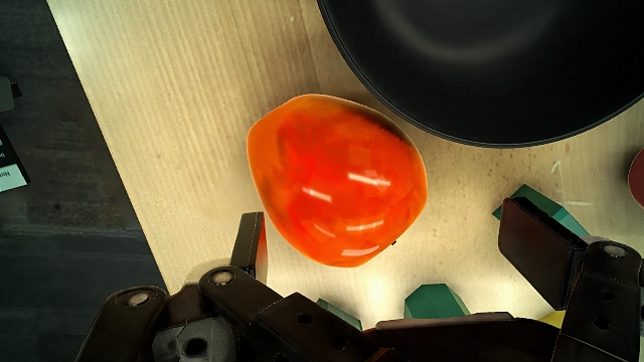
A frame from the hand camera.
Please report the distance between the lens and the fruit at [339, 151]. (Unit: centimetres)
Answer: 17.4
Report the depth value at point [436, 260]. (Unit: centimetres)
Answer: 26.9
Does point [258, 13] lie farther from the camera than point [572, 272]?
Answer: Yes
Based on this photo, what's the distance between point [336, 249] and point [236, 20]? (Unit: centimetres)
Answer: 12.9
